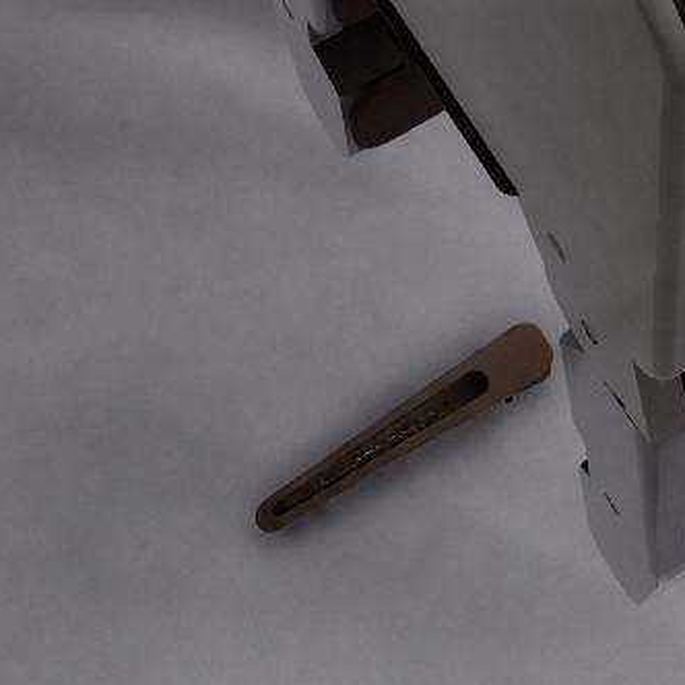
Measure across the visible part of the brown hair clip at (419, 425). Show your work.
True size: about 8.0 cm
Opposite edges: (263, 530), (548, 340)
Apparent size = sqrt((548 - 263)^2 + (530 - 340)^2) = 343 px
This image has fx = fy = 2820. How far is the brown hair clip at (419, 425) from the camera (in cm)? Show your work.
Distance = focal length * true size / apparent size = 2820 * 8.0 / 343 = 65.8 cm
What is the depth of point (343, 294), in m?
0.672
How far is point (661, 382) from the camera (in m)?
0.446
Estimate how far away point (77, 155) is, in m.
0.674
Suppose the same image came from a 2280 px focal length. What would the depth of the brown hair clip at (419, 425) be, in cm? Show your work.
Distance = focal length * true size / apparent size = 2280 * 8.0 / 343 = 53.2 cm
